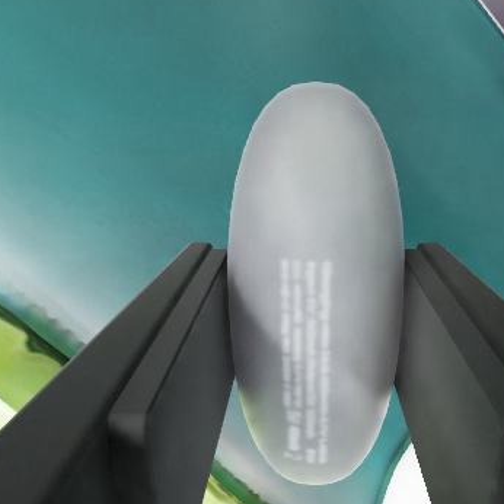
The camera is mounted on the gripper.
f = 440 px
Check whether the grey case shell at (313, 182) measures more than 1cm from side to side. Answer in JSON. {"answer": true}
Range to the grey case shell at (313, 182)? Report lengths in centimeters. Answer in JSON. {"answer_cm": 5.3}
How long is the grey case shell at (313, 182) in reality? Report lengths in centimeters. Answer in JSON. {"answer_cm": 6.0}
